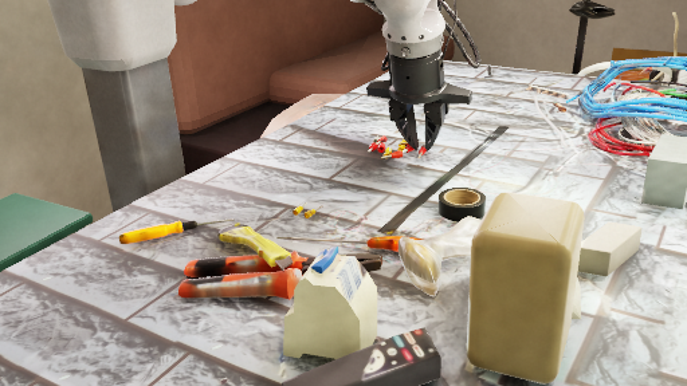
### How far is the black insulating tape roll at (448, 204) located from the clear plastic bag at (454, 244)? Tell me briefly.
Around 94 mm, point to point.

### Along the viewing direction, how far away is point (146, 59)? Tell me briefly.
1001 mm.

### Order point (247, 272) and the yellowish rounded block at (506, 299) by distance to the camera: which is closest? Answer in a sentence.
It's the yellowish rounded block at (506, 299).

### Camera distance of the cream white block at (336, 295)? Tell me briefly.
Depth: 536 mm.

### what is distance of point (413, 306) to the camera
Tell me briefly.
Somewhere near 633 mm.

